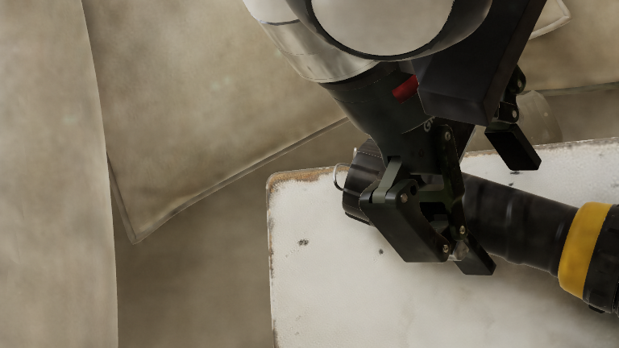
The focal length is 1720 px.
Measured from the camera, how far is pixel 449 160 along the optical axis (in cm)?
96.7

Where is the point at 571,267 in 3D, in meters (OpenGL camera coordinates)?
(0.153, -0.055, -1.011)

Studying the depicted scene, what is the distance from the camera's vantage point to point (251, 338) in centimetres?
137.8

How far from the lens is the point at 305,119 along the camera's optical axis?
4.215ft

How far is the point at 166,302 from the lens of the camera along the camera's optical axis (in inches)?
54.86

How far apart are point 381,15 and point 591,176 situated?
0.37 meters

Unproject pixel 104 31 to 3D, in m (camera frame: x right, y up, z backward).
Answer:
(-0.149, 0.104, -1.256)

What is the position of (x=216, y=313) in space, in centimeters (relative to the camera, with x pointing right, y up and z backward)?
(-7.5, -11.3, -138.6)

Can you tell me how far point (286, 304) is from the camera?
3.544 feet

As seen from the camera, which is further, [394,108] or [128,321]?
[128,321]

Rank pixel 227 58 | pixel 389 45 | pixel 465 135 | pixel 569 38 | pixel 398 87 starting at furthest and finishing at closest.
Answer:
pixel 569 38
pixel 227 58
pixel 465 135
pixel 398 87
pixel 389 45

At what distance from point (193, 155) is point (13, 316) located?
275 mm

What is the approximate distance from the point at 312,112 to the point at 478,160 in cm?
22.0

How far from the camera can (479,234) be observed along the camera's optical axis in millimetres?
1033

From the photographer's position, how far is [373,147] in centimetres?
105.7

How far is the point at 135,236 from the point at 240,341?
0.461 ft

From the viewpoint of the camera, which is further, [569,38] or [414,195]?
[569,38]

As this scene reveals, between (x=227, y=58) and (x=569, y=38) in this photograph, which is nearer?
(x=227, y=58)

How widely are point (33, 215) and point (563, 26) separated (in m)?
0.48

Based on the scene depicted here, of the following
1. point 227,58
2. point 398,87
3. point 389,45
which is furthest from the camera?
point 227,58

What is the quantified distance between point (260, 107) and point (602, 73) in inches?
10.96

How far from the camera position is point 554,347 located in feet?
3.45

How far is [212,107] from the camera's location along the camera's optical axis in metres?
1.26
